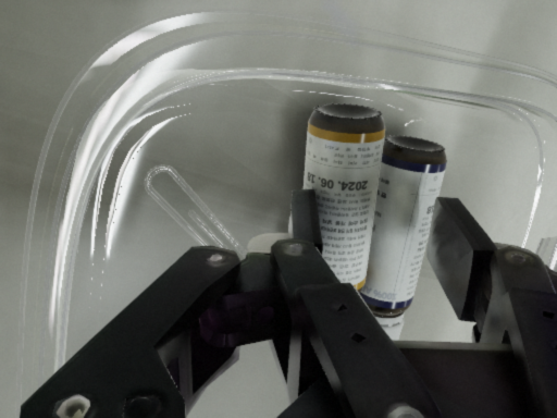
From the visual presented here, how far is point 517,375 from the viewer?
0.093 metres

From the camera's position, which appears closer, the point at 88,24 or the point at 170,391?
the point at 170,391

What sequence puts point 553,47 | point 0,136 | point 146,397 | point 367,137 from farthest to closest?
1. point 553,47
2. point 367,137
3. point 0,136
4. point 146,397

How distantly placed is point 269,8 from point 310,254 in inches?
3.02

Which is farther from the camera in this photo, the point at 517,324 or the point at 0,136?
the point at 0,136

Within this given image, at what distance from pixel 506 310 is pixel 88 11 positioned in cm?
11.8

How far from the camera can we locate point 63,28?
13.0 centimetres

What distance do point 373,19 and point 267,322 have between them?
107 millimetres

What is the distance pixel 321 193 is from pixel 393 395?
9.4 centimetres

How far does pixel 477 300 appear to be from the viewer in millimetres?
137

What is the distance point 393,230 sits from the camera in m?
0.183

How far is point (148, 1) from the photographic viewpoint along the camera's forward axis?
138 mm

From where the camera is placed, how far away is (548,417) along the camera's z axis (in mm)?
75

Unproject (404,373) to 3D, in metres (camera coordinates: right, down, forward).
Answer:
(0.019, 0.025, 0.081)

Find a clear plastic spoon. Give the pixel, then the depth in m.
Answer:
(205, 229), 0.166 m

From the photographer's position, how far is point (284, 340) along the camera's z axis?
12.9cm

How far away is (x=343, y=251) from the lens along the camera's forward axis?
17.1cm

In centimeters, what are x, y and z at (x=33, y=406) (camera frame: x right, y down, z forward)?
(-3.6, 2.9, 7.7)
